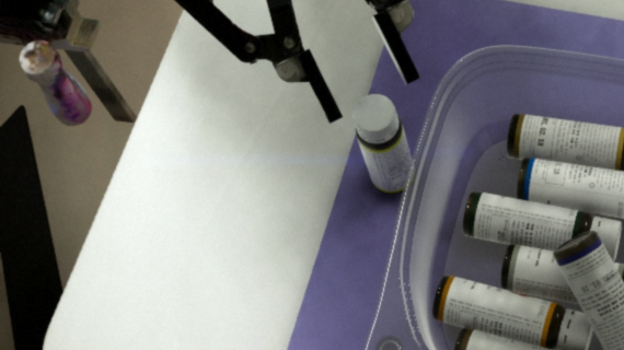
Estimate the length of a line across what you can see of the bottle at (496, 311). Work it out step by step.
Physical size ≈ 6.4 cm
Edge pixels: (434, 296), (560, 327)
Size in pixels = √((560 - 434)² + (327 - 296)²) = 130 px
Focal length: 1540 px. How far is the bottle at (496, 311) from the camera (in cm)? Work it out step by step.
Depth = focal length · physical size / size in pixels = 1540 · 6.4 / 130 = 75.8 cm
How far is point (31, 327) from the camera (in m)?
1.628
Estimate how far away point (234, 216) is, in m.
0.833
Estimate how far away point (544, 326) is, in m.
0.752
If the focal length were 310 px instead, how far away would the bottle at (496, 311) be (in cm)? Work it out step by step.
Depth = focal length · physical size / size in pixels = 310 · 6.4 / 130 = 15.3 cm
